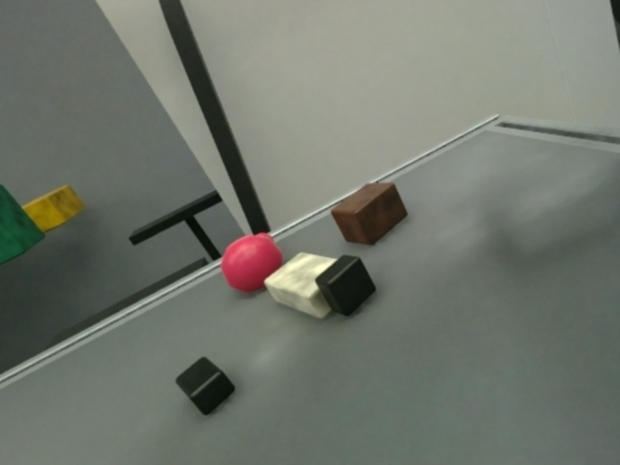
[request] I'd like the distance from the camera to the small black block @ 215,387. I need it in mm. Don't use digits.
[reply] two hundred seventy-eight millimetres
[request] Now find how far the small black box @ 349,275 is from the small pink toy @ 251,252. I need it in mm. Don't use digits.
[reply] one hundred twenty-seven millimetres
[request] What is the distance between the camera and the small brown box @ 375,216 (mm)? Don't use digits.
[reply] three hundred sixty millimetres
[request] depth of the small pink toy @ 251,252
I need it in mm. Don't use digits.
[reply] three hundred eighty-eight millimetres
